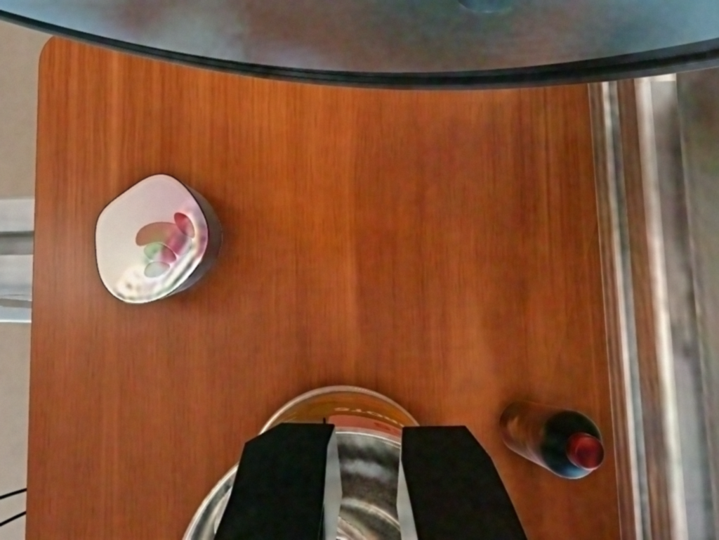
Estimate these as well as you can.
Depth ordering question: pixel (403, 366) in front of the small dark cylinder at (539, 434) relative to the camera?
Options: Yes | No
No
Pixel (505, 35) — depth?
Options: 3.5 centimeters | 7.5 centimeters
7.5 centimeters
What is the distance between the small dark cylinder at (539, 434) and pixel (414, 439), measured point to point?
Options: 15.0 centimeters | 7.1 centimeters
7.1 centimeters
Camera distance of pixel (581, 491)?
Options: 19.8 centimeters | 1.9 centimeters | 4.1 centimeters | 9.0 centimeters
19.8 centimeters
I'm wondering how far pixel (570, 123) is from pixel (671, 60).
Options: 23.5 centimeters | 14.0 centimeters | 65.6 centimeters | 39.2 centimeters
14.0 centimeters
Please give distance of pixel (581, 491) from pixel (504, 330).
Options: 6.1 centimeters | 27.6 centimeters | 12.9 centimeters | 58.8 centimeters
6.1 centimeters
